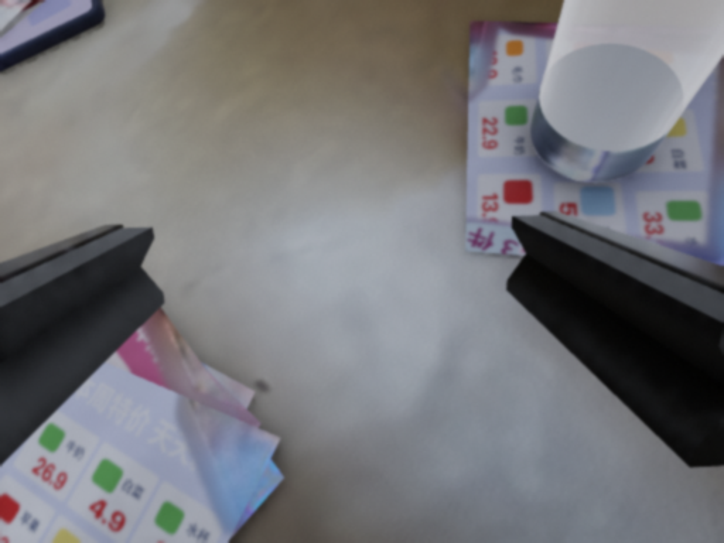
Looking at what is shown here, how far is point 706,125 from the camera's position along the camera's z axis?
219mm

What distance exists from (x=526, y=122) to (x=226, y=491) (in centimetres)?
22.9

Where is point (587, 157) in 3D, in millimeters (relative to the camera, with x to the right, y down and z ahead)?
(100, -50, 201)

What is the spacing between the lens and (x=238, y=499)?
7.67 inches

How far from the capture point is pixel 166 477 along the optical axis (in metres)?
0.203

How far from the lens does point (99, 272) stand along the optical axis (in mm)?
88

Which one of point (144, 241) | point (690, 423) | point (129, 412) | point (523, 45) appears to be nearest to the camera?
point (690, 423)

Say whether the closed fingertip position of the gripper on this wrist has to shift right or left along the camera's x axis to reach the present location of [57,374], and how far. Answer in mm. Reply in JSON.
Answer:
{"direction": "left", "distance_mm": 43}

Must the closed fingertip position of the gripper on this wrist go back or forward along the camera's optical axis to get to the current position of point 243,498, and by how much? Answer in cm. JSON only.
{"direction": "forward", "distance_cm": 6.1}

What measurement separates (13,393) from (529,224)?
10.3 cm

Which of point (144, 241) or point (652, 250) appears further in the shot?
point (144, 241)

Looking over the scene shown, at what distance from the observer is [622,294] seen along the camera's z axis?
72mm

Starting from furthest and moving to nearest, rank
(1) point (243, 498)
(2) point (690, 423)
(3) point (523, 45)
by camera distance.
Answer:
1. (3) point (523, 45)
2. (1) point (243, 498)
3. (2) point (690, 423)

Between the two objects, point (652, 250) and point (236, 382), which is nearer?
point (652, 250)

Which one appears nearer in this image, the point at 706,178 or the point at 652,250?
the point at 652,250

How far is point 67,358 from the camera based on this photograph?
0.079 metres

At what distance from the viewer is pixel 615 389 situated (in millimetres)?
73

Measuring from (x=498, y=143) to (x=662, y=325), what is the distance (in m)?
0.188

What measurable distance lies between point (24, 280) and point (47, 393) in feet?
0.061

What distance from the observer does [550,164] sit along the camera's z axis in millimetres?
220

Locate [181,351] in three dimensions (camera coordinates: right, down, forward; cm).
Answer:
(-8.9, 3.9, 22.4)

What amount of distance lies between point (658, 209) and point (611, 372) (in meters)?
0.170

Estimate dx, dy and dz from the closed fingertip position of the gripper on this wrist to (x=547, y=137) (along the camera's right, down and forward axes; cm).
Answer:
(9.3, -5.3, 7.5)

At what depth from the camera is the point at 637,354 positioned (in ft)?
0.236

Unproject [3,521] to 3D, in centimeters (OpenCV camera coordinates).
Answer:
(-16.5, 11.5, 20.9)

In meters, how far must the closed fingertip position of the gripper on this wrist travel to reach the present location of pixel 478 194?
0.118

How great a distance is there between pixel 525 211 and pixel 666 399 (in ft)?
0.548
